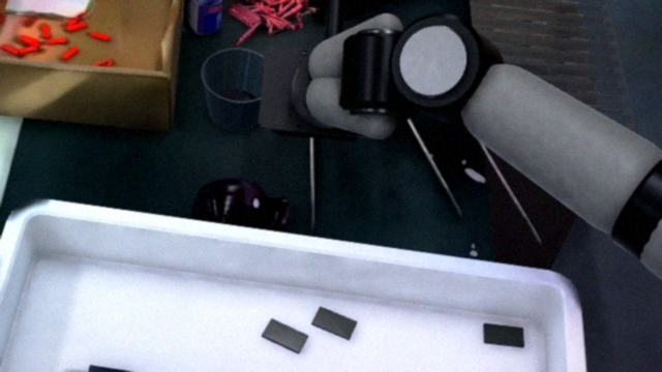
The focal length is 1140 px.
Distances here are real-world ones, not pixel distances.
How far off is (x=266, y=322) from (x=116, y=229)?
118 mm

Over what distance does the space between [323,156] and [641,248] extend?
382 millimetres

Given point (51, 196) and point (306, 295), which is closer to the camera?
point (306, 295)

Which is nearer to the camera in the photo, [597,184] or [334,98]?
[597,184]

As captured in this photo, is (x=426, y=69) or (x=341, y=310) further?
(x=341, y=310)

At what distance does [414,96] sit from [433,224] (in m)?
0.257

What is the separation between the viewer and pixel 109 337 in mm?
748

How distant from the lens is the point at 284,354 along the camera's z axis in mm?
757

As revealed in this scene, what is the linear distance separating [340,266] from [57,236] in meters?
0.191

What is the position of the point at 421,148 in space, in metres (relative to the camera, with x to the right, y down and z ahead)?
(0.081, -0.034, 1.016)

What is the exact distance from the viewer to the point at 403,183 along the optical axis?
987 mm

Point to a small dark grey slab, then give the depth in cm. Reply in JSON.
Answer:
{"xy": [296, 340], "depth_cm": 76.2}

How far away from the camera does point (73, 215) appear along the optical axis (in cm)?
74.9

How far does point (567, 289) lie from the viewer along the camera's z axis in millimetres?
765

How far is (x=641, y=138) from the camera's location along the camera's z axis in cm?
68.6

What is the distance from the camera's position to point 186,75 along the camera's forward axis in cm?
103.3

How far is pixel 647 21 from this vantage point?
2.343 metres

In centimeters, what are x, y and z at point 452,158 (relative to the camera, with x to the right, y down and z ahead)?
(10.8, -2.4, 101.3)
